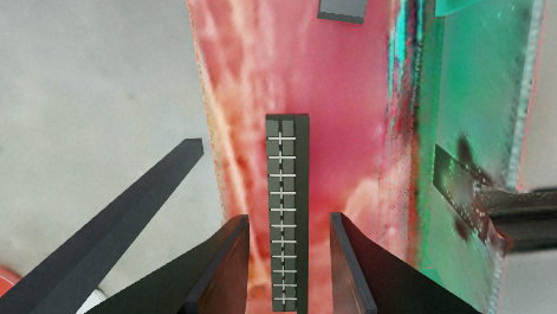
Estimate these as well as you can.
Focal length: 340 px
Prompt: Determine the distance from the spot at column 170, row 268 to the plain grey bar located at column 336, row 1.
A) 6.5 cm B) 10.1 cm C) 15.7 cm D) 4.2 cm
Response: B)

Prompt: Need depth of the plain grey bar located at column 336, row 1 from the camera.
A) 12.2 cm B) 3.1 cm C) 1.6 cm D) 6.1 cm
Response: A)

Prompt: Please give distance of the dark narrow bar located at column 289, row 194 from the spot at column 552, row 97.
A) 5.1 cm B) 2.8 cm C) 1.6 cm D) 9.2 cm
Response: D)

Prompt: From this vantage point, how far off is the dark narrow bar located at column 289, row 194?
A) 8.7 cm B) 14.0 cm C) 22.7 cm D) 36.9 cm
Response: B)

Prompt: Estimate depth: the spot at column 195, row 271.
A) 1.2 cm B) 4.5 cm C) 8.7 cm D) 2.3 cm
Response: C)

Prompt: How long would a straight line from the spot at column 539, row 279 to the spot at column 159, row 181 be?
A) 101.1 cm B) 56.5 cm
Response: B)

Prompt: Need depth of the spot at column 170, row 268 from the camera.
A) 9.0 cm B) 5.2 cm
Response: A)

